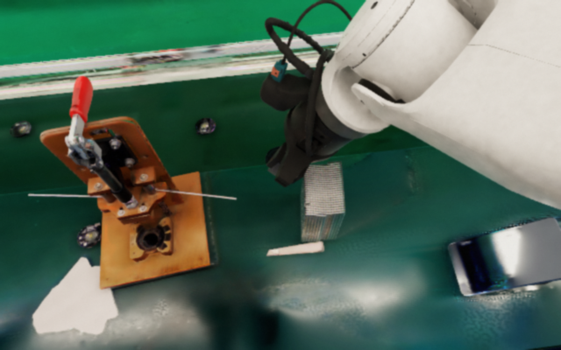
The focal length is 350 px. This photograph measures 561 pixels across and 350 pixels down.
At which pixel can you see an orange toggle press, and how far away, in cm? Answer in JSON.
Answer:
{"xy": [121, 164], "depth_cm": 49.9}

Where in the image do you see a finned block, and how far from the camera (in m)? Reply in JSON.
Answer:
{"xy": [322, 179], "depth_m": 0.554}

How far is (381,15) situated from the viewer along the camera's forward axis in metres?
0.231

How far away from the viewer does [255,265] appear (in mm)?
609

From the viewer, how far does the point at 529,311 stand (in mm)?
562

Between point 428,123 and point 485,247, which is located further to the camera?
point 485,247

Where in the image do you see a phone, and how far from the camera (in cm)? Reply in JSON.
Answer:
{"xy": [536, 258], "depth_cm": 51.8}

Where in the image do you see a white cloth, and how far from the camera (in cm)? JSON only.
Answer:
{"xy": [77, 304], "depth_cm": 58.2}

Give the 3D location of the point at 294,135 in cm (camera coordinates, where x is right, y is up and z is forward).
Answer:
(1.5, 4.4, 38.7)

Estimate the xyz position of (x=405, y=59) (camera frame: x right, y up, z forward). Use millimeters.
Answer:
(86, 79, 243)

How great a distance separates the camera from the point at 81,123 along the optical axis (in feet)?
1.360

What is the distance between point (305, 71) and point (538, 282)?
1.518 ft

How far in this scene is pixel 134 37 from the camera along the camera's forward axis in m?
0.793

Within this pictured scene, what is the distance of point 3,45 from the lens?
2.540ft

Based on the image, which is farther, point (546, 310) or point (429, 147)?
point (429, 147)

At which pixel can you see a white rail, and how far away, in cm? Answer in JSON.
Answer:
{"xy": [266, 44], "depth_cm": 78.2}

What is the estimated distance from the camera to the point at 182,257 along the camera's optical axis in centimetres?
59.6

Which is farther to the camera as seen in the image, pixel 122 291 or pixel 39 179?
pixel 39 179

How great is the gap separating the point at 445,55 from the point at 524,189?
10.3 cm

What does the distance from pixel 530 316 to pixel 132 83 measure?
90.3 cm

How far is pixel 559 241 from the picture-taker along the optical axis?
19.94 inches

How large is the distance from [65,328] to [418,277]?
0.580 metres
